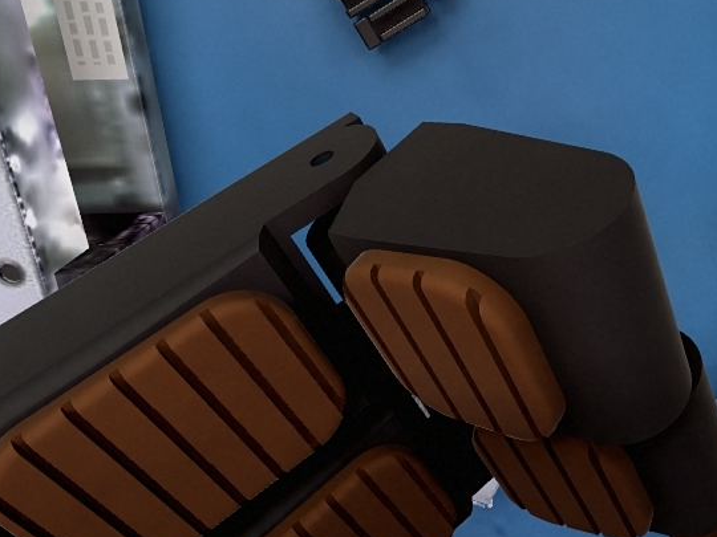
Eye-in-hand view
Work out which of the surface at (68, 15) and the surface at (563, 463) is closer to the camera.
the surface at (563, 463)
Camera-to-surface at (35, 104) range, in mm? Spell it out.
one hundred sixty-three millimetres
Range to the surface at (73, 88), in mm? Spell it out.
one hundred ninety millimetres
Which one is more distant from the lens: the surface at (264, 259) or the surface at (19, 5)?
the surface at (19, 5)
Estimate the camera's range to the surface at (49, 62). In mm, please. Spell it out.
one hundred eighty-nine millimetres
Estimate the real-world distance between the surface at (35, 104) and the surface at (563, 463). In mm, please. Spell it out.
one hundred forty-five millimetres
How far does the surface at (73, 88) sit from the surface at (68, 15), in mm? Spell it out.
eighteen millimetres
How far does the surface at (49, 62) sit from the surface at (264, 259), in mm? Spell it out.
one hundred fifty-eight millimetres
